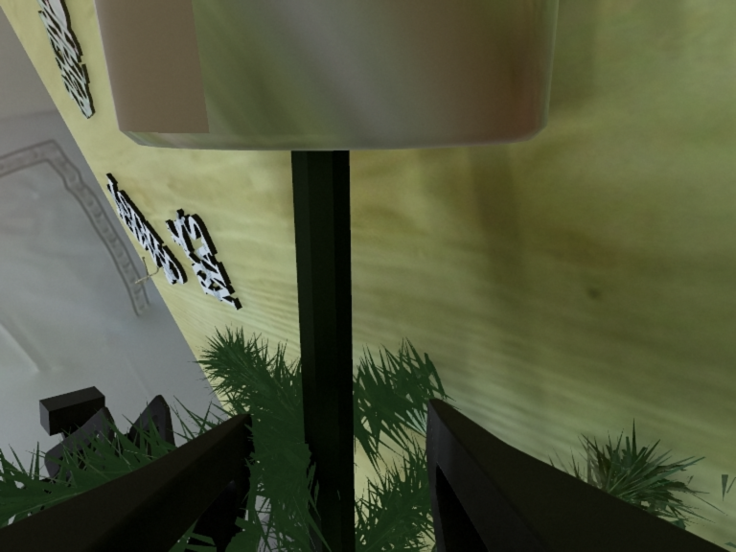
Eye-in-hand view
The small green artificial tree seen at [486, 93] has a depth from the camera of 6 centimetres.
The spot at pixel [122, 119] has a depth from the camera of 6 centimetres.
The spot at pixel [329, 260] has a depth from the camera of 9 centimetres.
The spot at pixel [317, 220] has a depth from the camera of 9 centimetres.
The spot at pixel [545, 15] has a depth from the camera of 6 centimetres.
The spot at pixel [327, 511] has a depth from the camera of 11 centimetres.
